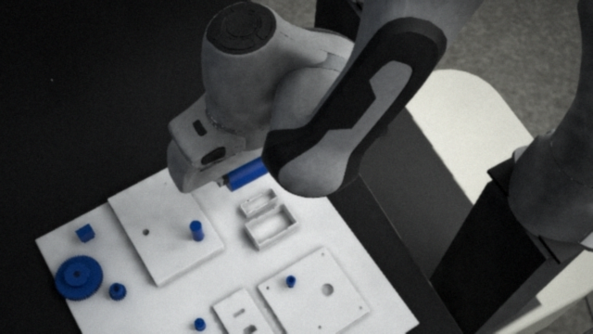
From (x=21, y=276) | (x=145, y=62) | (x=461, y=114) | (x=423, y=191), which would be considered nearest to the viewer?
(x=21, y=276)

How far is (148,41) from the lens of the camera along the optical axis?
3.776ft

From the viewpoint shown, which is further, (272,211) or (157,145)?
(157,145)

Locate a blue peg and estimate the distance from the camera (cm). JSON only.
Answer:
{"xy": [199, 237], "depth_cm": 95.1}

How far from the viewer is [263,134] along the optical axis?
803 millimetres

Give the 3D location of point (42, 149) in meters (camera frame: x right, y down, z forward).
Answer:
(-0.383, -0.026, 1.046)

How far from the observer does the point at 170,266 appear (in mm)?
943

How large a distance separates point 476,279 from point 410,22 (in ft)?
2.567

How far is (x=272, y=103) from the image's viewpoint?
30.23 inches

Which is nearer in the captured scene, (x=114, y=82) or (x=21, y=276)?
(x=21, y=276)

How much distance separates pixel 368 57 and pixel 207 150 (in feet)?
0.928

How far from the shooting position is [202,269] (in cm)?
95.7

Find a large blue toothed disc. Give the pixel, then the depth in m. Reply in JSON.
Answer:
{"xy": [87, 276], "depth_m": 0.925}

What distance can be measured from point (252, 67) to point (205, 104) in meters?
0.137

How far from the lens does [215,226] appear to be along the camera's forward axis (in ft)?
3.244

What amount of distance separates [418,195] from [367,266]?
2.113 ft

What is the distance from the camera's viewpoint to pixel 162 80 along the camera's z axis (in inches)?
43.88

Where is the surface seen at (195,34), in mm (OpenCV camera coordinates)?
(-168, -221, 1161)

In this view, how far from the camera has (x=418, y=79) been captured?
1.905 feet
